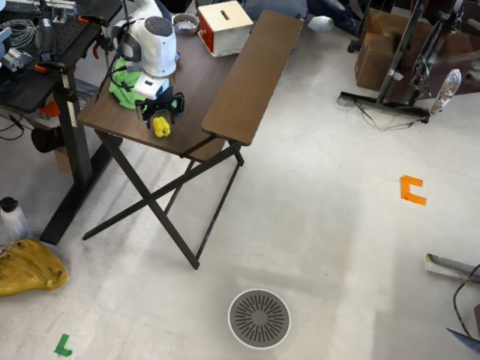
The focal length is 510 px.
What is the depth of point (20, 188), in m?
2.216
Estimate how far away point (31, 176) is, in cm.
226.1
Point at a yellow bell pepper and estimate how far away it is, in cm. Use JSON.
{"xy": [160, 126], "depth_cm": 151.5}
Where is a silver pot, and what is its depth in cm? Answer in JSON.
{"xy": [187, 25], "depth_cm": 190.2}
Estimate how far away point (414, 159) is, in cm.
257.2
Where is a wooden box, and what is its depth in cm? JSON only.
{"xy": [217, 32], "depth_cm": 172.5}
